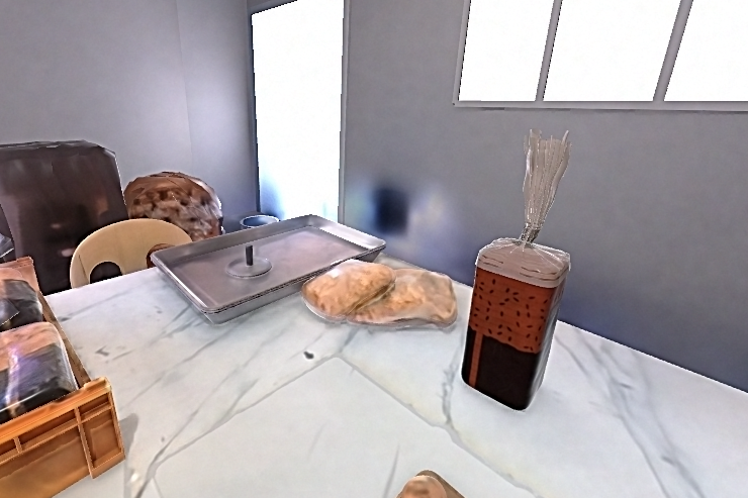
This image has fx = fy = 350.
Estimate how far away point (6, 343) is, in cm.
50.9
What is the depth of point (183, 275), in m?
0.92
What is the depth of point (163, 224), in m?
1.18
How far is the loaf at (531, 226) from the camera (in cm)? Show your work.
Physical span ≈ 41.1 cm
Endpoints: (490, 397), (554, 134)
Span in pixels = sqrt((554 - 490)^2 + (397 - 134)^2) = 271 px
Distance from the camera = focal length * physical span / span in pixels = 350 * 41.1 / 271 = 53.1 cm
